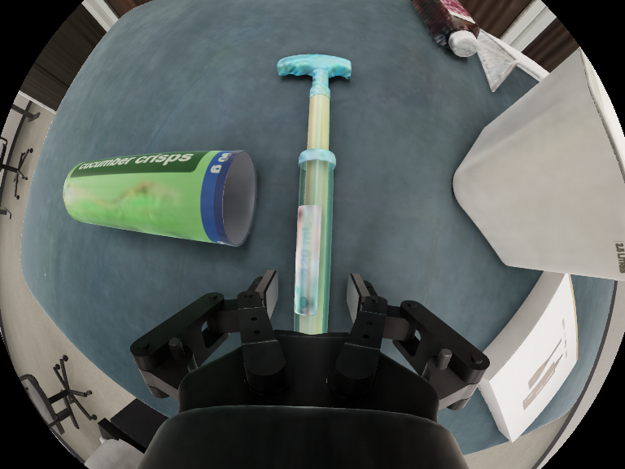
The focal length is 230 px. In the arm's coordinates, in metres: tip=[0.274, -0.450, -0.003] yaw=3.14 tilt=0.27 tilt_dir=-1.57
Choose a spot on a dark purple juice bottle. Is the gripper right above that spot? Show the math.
Dark purple juice bottle: pixel (450, 19)
Where the gripper would land: (312, 286)
Error right in the image ≈ 0.156 m
Error up in the image ≈ 0.304 m
Image right, in the arm's axes = (cos(yaw), sin(yaw)) = (cos(3.14), sin(3.14)) = (-1.000, 0.002)
Image up, in the arm's axes = (-sin(yaw), cos(yaw)) = (-0.002, -1.000)
Move = error right × image right + error up × image up = 0.156 × (-1.000, 0.002) + 0.304 × (-0.002, -1.000) = (-0.157, -0.304) m
Goal = tip + move = (0.274, -0.450) + (-0.157, -0.304) = (0.117, -0.754) m
Length of the move = √((-0.157)² + (-0.304)²) = 0.342 m
Lined up (within 0.02 m)? 0.342 ≥ 0.02, so no
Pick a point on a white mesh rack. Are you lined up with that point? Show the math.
White mesh rack: pixel (496, 58)
Where the gripper would land: (312, 286)
Error right in the image ≈ 0.241 m
Error up in the image ≈ 0.288 m
Image right, in the arm's axes = (cos(yaw), sin(yaw)) = (cos(3.14), sin(3.14)) = (-1.000, 0.002)
Image up, in the arm's axes = (-sin(yaw), cos(yaw)) = (-0.002, -1.000)
Move = error right × image right + error up × image up = 0.241 × (-1.000, 0.002) + 0.288 × (-0.002, -1.000) = (-0.242, -0.288) m
Goal = tip + move = (0.274, -0.450) + (-0.242, -0.288) = (0.032, -0.738) m
Length of the move = √((-0.242)² + (-0.288)²) = 0.376 m
Lined up (within 0.02 m)? 0.376 ≥ 0.02, so no
